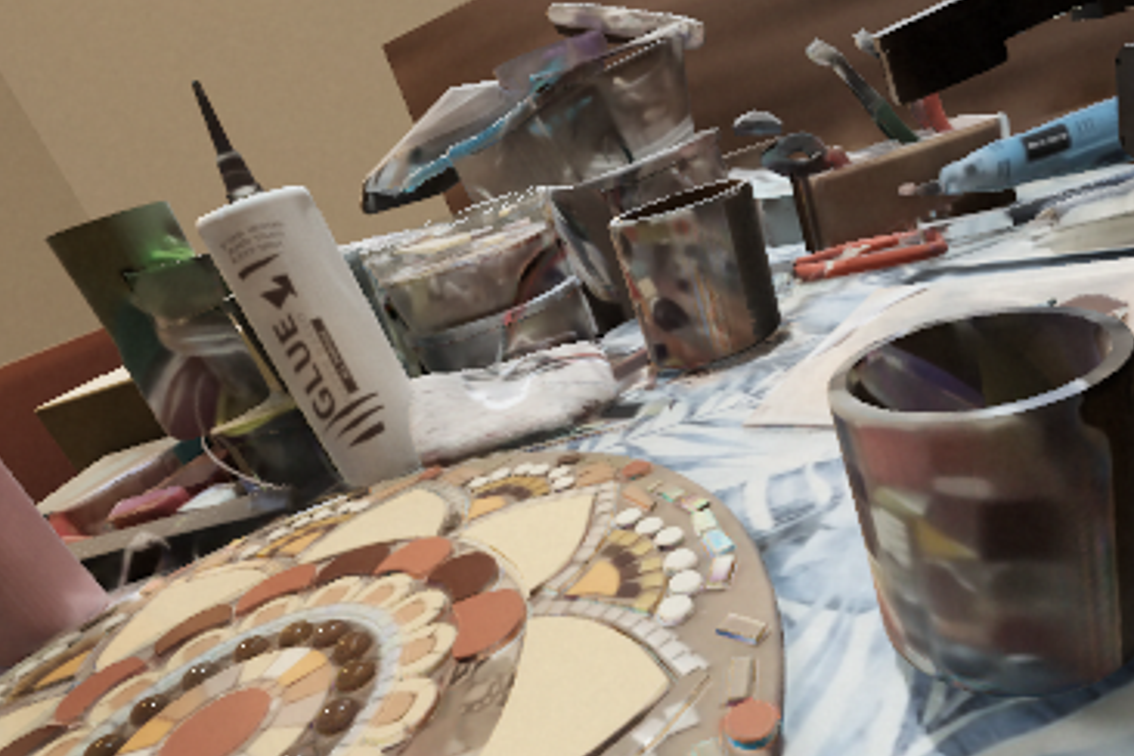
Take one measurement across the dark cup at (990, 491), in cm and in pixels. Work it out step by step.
Actual size ≈ 12.1 cm
Edge pixels: (980, 310), (1003, 696)
Apparent size = √((1003 − 980)² + (696 − 310)²) = 387 px
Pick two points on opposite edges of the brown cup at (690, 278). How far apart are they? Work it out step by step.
Actual size ≈ 10.7 cm
Edge pixels: (632, 297), (767, 255)
Apparent size = √((767 − 632)² + (297 − 255)²) = 141 px
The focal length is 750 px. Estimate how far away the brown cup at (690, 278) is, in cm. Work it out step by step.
Distance = focal length × actual size ÷ apparent size = 750 × 10.7 ÷ 141 = 56.9 cm
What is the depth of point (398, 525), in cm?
46.0
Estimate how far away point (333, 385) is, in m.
0.53
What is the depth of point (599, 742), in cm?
24.6
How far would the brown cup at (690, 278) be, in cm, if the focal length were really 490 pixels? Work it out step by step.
Distance = focal length × actual size ÷ apparent size = 490 × 10.7 ÷ 141 = 37.2 cm
